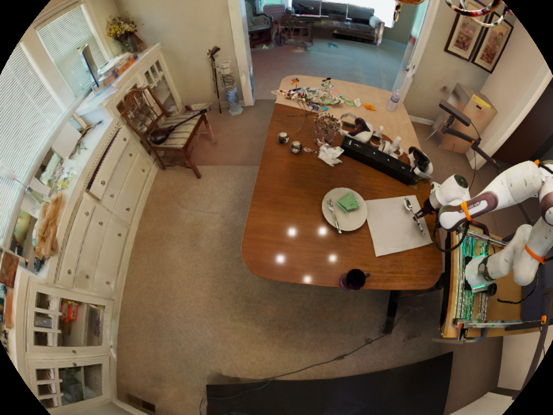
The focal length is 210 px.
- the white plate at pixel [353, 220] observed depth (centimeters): 92.3
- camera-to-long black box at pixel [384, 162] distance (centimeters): 99.3
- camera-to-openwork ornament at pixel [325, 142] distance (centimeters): 110.8
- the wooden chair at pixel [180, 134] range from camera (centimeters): 167.7
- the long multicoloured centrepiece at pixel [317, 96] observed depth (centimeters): 123.9
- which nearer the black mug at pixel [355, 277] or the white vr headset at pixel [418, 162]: black mug
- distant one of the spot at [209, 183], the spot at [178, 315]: spot at [209, 183]
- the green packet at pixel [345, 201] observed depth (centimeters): 93.8
